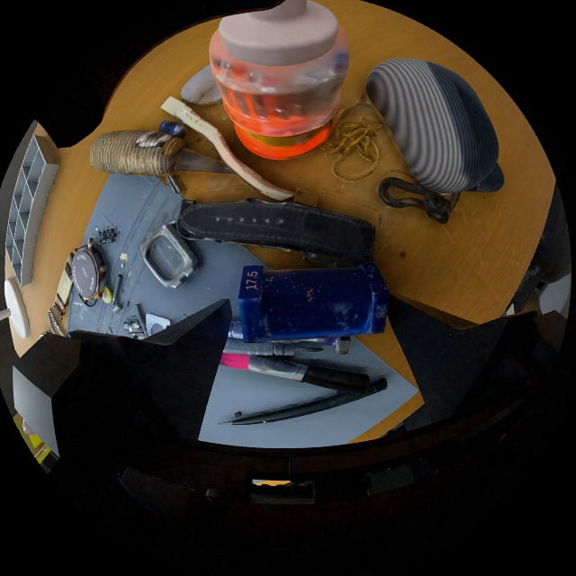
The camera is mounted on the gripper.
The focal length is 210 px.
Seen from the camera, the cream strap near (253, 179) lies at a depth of 97mm.
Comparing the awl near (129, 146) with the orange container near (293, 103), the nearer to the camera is the orange container.
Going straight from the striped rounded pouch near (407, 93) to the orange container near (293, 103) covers 77mm.
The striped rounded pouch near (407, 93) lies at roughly 65mm from the camera.
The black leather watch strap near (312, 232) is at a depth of 106mm.
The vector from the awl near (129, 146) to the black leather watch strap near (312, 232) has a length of 122mm.
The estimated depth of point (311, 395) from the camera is 156mm.
